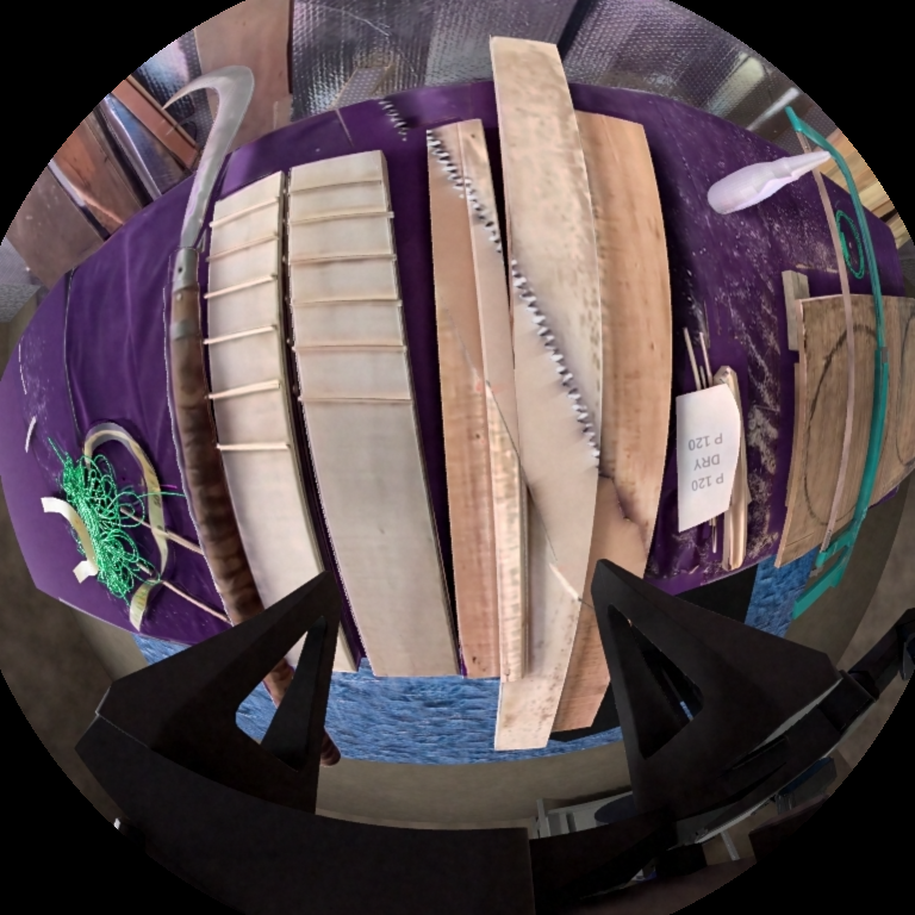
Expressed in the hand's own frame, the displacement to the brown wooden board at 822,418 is 29.1 cm right, 3.8 cm up and 8.5 cm forward.
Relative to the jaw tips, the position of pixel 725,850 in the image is lower.
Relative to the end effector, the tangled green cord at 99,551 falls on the left.
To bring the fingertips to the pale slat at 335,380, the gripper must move 7.5 cm left, 4.0 cm up and 12.2 cm forward.
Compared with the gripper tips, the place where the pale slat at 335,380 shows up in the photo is higher.
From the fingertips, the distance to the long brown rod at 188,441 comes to 20.9 cm.
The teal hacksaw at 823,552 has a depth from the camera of 19.9 cm.
